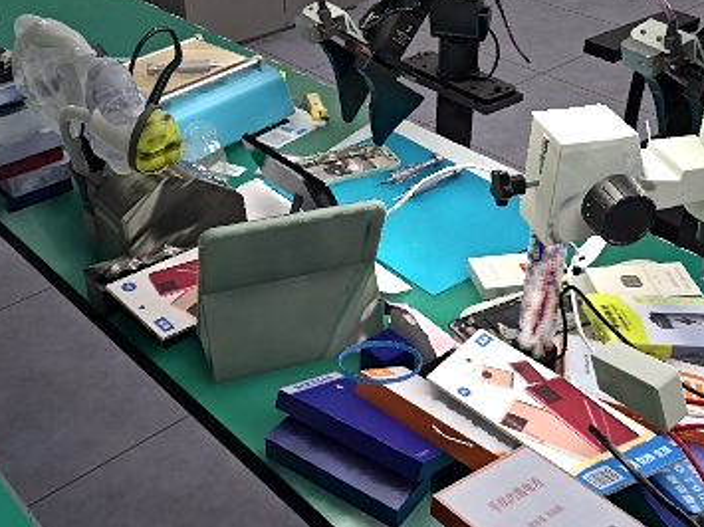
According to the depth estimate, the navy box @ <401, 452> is 741 mm from the camera.
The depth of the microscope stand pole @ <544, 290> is 806 mm.
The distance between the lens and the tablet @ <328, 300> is 901 mm.
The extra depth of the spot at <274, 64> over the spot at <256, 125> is 233 mm.
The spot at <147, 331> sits 939 mm from the camera.
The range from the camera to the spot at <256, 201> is 1163 mm.
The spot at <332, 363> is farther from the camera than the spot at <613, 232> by 178 mm.
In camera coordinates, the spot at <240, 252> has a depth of 828 mm.
